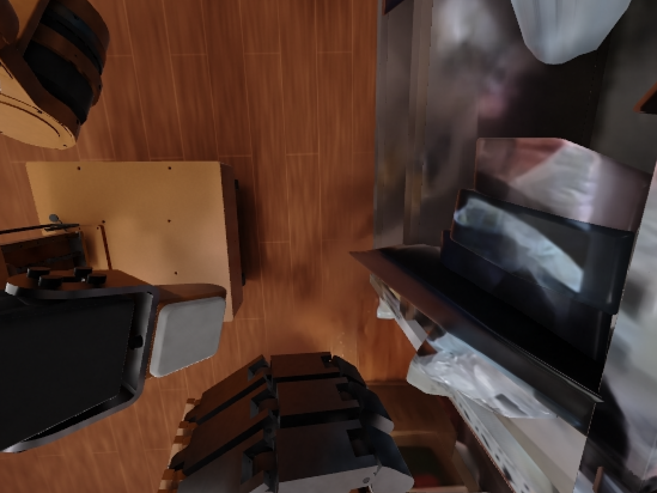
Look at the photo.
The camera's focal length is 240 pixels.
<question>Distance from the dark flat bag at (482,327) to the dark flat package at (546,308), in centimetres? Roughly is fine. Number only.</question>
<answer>11</answer>
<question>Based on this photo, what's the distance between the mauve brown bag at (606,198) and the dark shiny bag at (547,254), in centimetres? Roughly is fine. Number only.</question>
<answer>9</answer>
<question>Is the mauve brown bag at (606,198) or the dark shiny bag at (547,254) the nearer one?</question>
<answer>mauve brown bag</answer>
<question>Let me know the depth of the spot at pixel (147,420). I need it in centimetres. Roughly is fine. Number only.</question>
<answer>133</answer>
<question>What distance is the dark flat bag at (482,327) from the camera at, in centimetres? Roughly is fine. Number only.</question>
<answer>37</answer>
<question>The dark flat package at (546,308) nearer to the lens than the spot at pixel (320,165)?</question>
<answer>yes</answer>
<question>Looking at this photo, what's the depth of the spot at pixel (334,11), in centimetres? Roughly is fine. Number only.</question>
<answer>97</answer>
